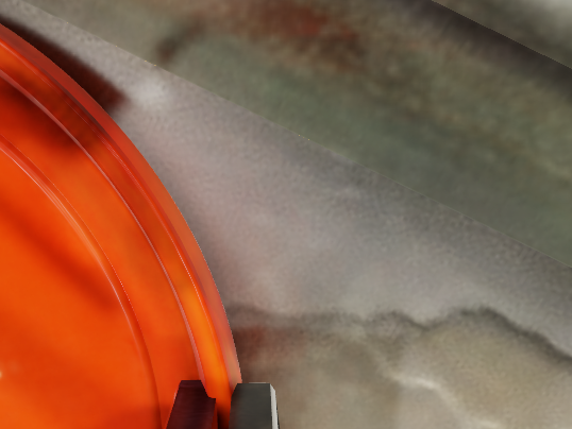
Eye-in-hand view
[INFO] estimated 3D distance, the surface at column 145, row 151 to the surface at column 28, row 135: 21 millimeters
[INFO] sensor-to-surface at column 248, row 100 distance: 104 millimeters
[INFO] the surface at column 560, row 127 camera distance: 97 millimeters
[INFO] depth reading for the surface at column 145, row 151: 108 millimeters
